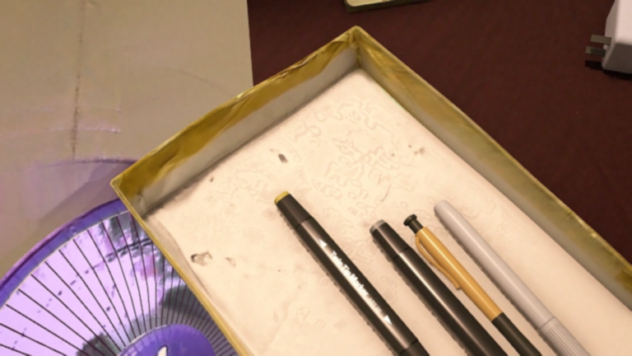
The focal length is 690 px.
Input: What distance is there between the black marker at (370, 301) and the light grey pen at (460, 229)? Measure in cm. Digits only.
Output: 7.2
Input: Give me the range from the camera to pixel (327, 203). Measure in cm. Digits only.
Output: 44.7
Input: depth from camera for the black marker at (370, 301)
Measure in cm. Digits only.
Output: 40.1
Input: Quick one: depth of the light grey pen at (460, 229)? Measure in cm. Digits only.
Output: 42.2
